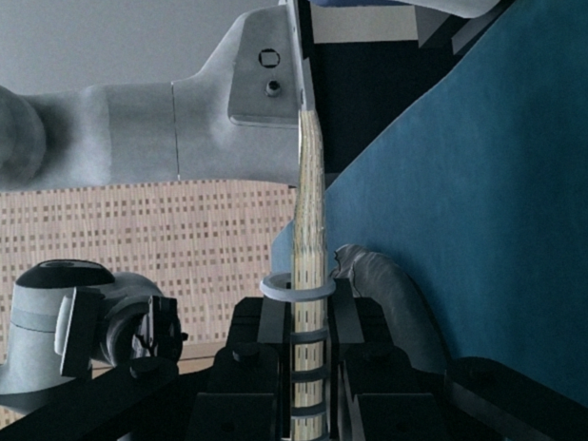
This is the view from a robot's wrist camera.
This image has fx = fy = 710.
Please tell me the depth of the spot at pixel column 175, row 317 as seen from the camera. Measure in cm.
67.6 cm.
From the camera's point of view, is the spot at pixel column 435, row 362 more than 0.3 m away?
Yep.
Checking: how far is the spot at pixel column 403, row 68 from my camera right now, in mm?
768 mm.
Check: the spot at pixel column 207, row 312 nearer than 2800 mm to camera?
Yep.
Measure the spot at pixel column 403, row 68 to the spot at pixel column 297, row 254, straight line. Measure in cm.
65.1 cm.
